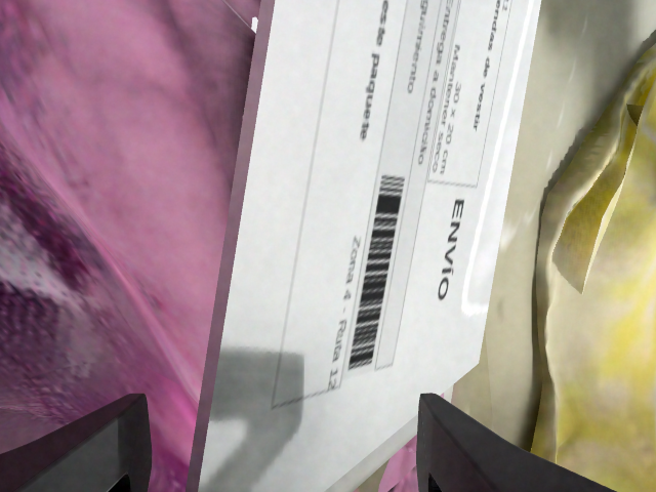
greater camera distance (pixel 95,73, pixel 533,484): Pixel 95,73
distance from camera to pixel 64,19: 120 mm
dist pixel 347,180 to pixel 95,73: 43 mm
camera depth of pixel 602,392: 323 mm
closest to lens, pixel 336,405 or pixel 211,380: Pixel 211,380
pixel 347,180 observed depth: 134 mm
